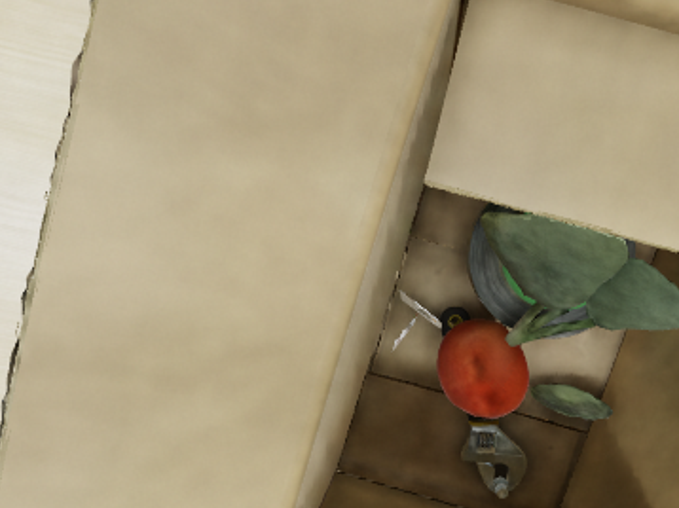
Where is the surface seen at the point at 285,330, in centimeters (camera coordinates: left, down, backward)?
(1.8, 2.9, -20.5)

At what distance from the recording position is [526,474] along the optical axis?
0.454 metres

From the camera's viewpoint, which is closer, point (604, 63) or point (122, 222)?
point (122, 222)

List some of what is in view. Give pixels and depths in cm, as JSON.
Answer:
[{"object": "adjustable wrench", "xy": [494, 453], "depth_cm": 44.4}, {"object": "plush radish", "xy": [473, 361], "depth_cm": 37.6}]

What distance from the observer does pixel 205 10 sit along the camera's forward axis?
173 mm

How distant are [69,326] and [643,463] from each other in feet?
1.129

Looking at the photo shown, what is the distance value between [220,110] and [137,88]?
0.023 m

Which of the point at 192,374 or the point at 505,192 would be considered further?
the point at 505,192

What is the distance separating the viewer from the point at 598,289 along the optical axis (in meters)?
0.331

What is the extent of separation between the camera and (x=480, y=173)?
0.735 feet

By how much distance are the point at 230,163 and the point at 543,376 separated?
1.202 feet

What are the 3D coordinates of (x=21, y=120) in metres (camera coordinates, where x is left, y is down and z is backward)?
(0.255, -0.105, -0.526)

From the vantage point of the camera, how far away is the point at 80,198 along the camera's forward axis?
0.167m

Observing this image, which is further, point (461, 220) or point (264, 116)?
point (461, 220)

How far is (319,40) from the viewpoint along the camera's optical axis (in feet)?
0.621

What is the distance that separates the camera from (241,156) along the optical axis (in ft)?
0.608

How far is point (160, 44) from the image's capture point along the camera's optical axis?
6.66 inches

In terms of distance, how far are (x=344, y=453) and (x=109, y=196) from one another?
14.63 inches
